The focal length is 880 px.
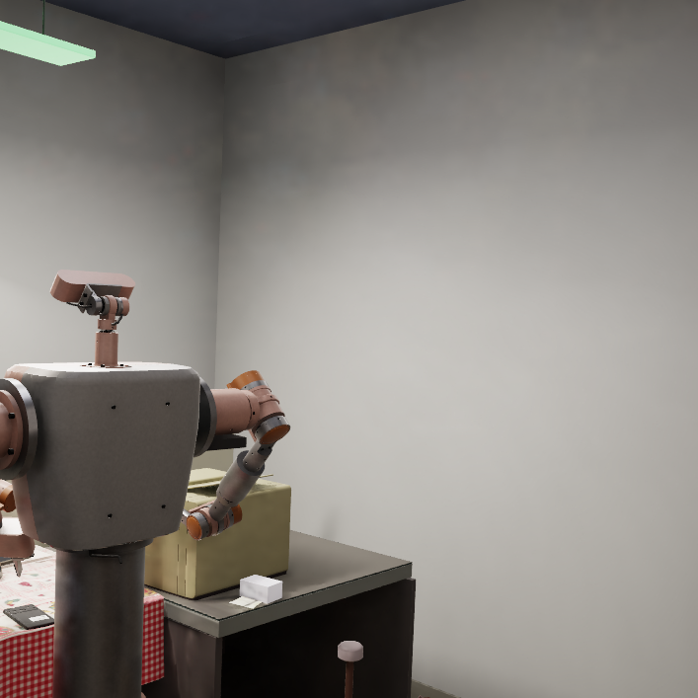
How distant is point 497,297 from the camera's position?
3.303 meters

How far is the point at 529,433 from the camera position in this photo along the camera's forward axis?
3.212m

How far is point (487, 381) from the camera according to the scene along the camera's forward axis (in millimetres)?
3332

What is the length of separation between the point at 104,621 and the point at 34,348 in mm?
2342

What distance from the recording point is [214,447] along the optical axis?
173.5 cm

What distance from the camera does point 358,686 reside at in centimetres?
275.9

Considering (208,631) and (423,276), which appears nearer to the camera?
(208,631)

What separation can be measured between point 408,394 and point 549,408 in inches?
25.09

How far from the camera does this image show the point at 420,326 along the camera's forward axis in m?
3.540

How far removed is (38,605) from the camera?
6.991ft

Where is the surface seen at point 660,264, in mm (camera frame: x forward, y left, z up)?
(2890, -1019, 277)

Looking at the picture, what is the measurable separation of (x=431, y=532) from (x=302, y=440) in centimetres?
78.5

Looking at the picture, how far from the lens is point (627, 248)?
296.6 centimetres

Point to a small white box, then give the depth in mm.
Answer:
[269, 586], 2219 mm

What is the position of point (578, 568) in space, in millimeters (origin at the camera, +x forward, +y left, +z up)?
(3086, -803, -768)

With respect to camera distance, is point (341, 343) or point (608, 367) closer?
point (608, 367)

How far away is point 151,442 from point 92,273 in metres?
0.330

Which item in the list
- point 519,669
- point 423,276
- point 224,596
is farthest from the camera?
point 423,276
